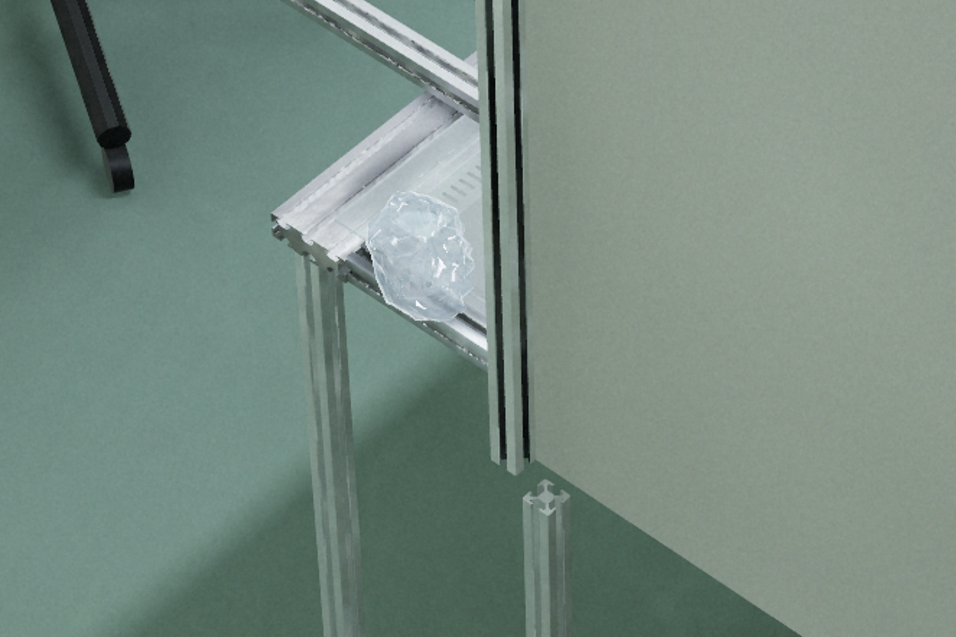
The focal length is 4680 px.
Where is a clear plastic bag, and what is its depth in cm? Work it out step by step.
Position in the image: (413, 228)
Edge pixels: (374, 270), (467, 241)
Size in the image = sqrt((467 - 374)^2 + (270 - 241)^2) = 97 px
True size: about 8.5 cm
Depth = focal length * true size / size in the image = 4680 * 8.5 / 97 = 410.1 cm
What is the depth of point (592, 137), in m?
3.692
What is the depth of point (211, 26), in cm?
545.5
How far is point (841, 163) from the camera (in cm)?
347.1
